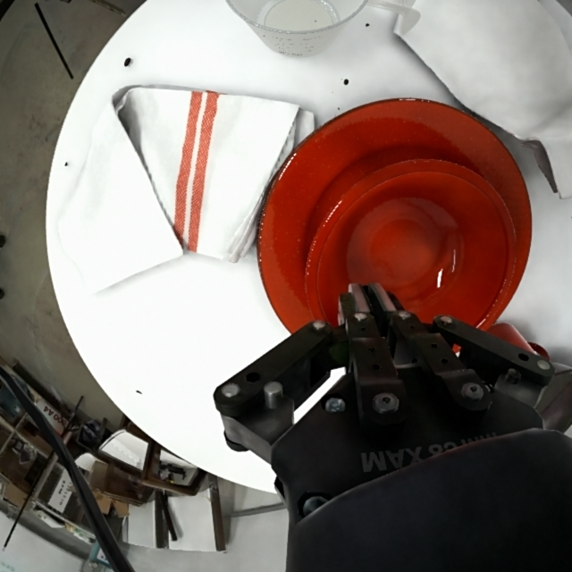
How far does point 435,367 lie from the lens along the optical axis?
0.08 metres

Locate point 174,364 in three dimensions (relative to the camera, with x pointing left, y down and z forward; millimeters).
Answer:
(142, 100, 353)

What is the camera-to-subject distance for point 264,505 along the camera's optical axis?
3.359 feet

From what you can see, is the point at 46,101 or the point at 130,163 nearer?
the point at 130,163

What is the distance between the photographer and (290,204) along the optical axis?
0.22 metres

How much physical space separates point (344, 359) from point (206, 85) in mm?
234

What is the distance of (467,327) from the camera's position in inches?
4.29

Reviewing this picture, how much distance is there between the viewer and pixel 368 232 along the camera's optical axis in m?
0.24

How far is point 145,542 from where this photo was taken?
3.696 feet

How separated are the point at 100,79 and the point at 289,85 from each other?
0.18 metres

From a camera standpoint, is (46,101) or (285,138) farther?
(46,101)

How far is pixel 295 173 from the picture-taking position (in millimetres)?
207

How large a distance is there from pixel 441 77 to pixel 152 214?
0.893ft

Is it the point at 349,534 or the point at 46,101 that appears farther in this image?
the point at 46,101

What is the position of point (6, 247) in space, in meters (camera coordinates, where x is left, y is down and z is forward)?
(1.528, -0.213, 1.111)

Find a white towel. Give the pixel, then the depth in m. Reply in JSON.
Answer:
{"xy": [172, 201], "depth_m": 0.234}

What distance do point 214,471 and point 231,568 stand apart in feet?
2.75

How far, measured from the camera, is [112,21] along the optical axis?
2.130 feet
